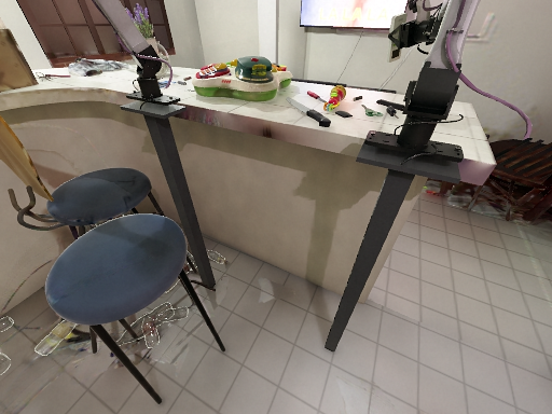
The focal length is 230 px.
- depth to the large black handled knife at pixel 325,121: 0.72 m
- range to the grey cloth at pixel 80,66: 1.31 m
- depth of the toy activity table at pixel 259,72: 0.90 m
- the surface at 239,404-to-surface at 402,271 depth gap: 0.61 m
- farthest of the surface at 209,182 and the stool at pixel 110,277: The surface at 209,182
- the surface at 481,166 distance to camera: 0.57 m
